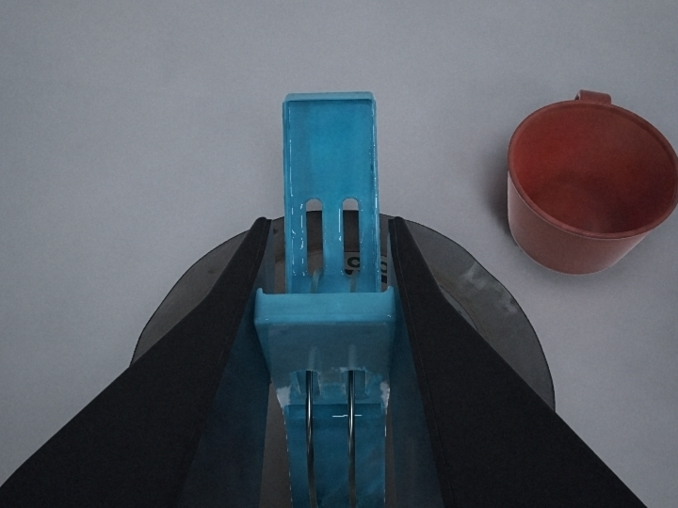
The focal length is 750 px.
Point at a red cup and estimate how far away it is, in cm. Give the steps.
Pixel: (602, 178)
Edges: (515, 239), (648, 122)
Size in the image = √((648 - 515)² + (239 - 122)²) = 177 px
Real size ≈ 6.2 cm
Depth = focal length × real size / size in the image = 750 × 6.2 / 177 = 26.3 cm
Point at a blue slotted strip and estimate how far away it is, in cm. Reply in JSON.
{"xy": [328, 413], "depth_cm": 16.4}
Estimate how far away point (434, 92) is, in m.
0.329
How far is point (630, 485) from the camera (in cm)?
23.8
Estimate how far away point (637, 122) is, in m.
0.267
